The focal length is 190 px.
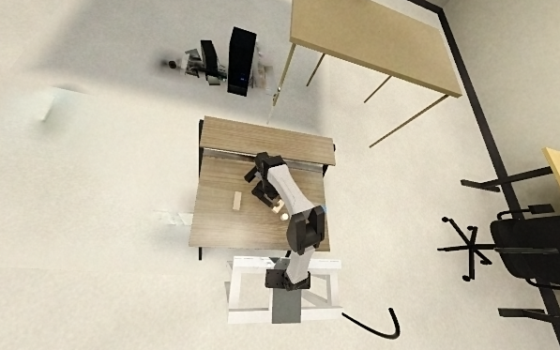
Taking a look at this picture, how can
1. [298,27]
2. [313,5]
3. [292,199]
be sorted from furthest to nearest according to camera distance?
[313,5], [298,27], [292,199]

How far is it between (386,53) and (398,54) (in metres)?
0.11

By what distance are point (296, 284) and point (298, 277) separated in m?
0.06

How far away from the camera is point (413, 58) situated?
142.7cm

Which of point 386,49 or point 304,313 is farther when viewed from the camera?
point 386,49

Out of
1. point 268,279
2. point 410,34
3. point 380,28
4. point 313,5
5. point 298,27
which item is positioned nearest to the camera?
point 268,279

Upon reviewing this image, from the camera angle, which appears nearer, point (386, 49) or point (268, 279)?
point (268, 279)

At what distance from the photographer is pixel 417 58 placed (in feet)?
4.75

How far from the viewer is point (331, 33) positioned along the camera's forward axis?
1.25 m

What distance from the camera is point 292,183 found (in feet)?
1.83

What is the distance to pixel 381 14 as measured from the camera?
5.001 ft

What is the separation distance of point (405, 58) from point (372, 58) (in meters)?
0.32

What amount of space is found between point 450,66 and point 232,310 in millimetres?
2223

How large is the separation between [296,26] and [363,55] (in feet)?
1.52

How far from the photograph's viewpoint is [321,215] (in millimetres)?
496

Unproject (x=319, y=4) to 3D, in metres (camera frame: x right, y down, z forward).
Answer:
(0.265, -1.153, 1.325)

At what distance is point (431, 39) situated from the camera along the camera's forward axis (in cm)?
161.9

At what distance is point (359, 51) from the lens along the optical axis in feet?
4.16

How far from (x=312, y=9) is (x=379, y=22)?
56.8cm

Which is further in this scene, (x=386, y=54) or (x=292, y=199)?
(x=386, y=54)

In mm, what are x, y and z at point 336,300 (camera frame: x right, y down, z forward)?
(264, 595, 875)

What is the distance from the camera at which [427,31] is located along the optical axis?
1649 millimetres

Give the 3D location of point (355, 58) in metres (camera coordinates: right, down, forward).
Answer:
(0.478, -0.729, 1.229)
